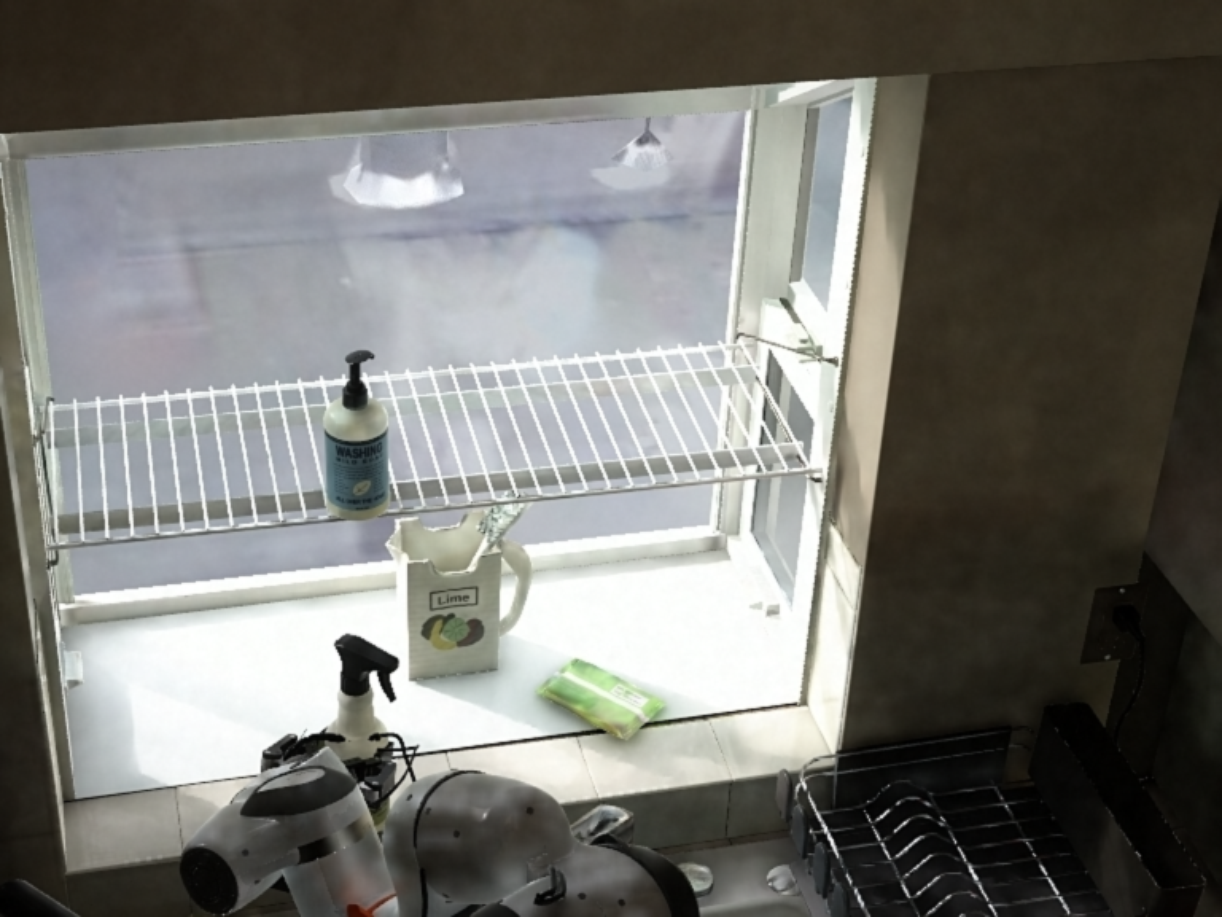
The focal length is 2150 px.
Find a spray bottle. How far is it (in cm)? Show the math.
Location: (355, 709)
Endpoints: (330, 723), (383, 723)
Apparent size = 383 − 330 = 53 px
Physical size ≈ 5.6 cm
Depth = focal length × physical size ÷ apparent size = 2150 × 5.6 ÷ 53 = 227.2 cm
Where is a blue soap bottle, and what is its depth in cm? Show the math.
Location: (354, 438)
Endpoints: (324, 459), (388, 457)
Apparent size = √((388 − 324)² + (459 − 457)²) = 64 px
Physical size ≈ 6.6 cm
Depth = focal length × physical size ÷ apparent size = 2150 × 6.6 ÷ 64 = 221.7 cm
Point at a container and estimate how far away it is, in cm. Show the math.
Location: (446, 636)
Endpoints: (455, 525), (474, 675)
Apparent size = √((474 − 455)² + (675 − 525)²) = 151 px
Physical size ≈ 18.1 cm
Depth = focal length × physical size ÷ apparent size = 2150 × 18.1 ÷ 151 = 257.7 cm
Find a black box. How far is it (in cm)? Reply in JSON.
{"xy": [1124, 857], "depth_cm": 231.2}
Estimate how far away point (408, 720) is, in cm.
251.2
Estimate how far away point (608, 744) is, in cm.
249.6
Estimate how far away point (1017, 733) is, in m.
2.520
